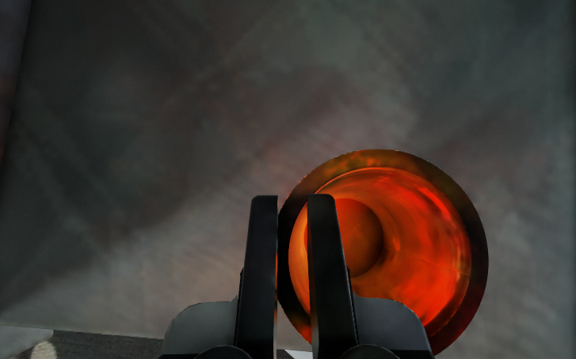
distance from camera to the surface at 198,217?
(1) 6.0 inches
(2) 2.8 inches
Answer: 1
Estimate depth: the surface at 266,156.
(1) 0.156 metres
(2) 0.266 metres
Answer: 1
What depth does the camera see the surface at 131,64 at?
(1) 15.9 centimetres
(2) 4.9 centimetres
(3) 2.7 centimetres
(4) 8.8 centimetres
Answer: 1
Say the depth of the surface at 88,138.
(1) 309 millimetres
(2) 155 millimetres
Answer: 2
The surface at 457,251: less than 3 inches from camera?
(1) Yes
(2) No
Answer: 2
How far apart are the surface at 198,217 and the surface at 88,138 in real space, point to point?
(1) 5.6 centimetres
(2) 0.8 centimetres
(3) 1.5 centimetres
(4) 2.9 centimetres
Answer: 1
